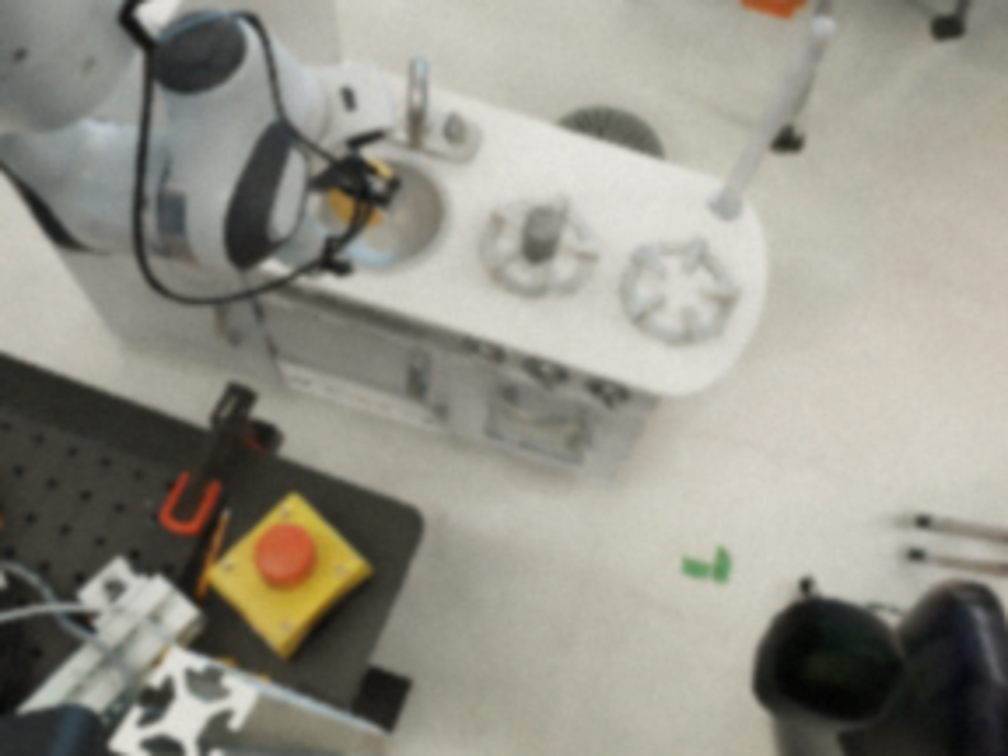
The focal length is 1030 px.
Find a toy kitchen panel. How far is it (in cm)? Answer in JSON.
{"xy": [474, 404], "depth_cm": 135.5}
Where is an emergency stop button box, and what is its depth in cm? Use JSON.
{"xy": [278, 565], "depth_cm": 64.8}
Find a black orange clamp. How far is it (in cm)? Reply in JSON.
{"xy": [197, 491], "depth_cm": 73.5}
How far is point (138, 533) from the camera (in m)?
0.725
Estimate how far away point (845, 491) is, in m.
1.599
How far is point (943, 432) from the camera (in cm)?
167.6
